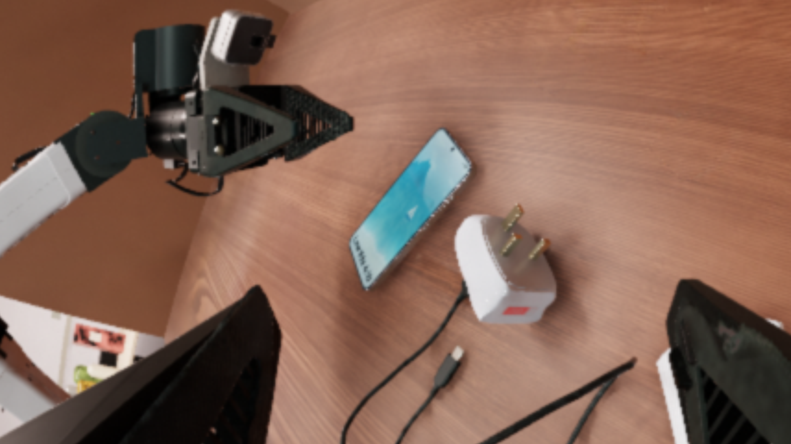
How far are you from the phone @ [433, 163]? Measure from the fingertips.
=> 11.7in
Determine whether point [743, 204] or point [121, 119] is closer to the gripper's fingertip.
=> point [743, 204]
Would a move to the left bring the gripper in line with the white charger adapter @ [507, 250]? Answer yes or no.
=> no
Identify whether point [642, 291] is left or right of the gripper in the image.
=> right
